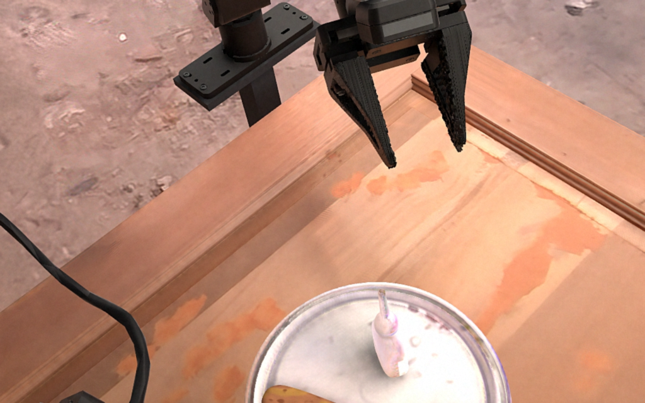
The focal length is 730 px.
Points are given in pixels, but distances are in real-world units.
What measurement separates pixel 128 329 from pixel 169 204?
52.9 centimetres

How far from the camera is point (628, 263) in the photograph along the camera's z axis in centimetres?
77.4

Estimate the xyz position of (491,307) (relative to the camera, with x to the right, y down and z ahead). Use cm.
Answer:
(17.8, 11.1, 76.1)

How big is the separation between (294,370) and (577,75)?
178.7 centimetres

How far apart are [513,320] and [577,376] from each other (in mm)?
83

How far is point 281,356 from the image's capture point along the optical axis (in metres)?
0.537

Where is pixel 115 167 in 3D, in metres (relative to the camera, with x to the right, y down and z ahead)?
(-0.590, -0.096, 2.068)

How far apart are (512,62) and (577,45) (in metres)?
0.207

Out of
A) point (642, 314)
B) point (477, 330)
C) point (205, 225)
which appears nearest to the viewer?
point (477, 330)

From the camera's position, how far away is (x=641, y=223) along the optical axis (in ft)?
2.644

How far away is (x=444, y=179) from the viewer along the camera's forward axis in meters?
0.870

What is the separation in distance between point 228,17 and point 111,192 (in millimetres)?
1219

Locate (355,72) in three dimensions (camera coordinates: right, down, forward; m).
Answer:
(0.022, -0.085, 0.474)

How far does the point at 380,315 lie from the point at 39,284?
1.696 ft

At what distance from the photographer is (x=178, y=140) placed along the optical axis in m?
2.101

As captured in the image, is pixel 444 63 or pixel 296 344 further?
pixel 296 344

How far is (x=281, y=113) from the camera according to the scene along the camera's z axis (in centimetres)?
96.3

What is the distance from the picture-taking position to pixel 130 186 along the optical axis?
2018 millimetres

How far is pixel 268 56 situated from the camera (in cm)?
100.4

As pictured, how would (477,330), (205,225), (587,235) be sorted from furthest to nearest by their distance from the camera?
(205,225)
(587,235)
(477,330)

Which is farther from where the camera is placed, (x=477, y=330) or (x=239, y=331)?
(x=239, y=331)

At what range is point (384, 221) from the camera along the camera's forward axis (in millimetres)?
843

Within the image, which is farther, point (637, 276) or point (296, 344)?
point (637, 276)
